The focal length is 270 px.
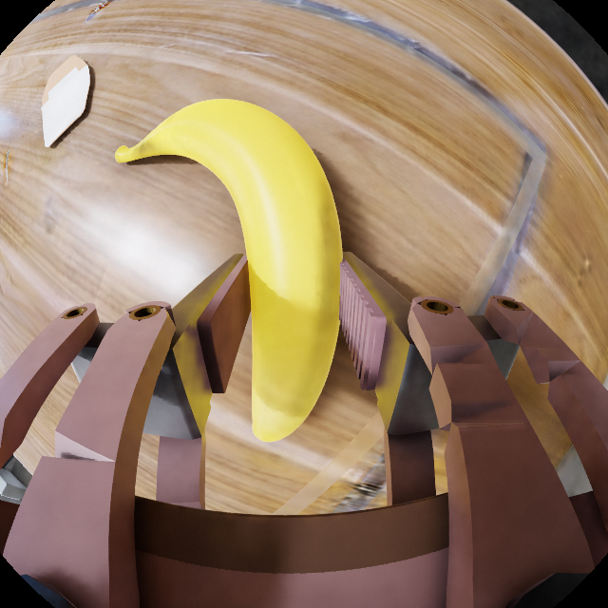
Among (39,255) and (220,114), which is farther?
(39,255)

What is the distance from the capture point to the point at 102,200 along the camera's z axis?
0.117 meters

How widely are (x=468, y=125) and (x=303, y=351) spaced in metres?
0.165

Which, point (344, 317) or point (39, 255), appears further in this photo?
point (39, 255)

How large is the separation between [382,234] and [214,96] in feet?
0.396

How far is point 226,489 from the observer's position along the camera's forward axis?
0.138 m

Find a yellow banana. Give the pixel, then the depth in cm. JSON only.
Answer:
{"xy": [237, 149], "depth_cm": 8.0}

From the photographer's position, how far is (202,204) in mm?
121

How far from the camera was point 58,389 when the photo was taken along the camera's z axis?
0.127 metres

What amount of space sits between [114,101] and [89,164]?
0.047 meters

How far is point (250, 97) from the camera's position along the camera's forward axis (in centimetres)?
11.5

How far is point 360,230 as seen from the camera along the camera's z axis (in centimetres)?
12.5

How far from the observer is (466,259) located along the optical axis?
0.128 metres

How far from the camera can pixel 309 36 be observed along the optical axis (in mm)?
111

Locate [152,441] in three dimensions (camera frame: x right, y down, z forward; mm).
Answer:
(-93, 84, 133)

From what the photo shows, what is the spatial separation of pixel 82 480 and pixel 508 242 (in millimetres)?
189

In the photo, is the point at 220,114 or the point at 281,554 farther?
the point at 220,114

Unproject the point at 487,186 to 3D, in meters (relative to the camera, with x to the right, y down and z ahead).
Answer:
(0.109, -0.070, 0.124)
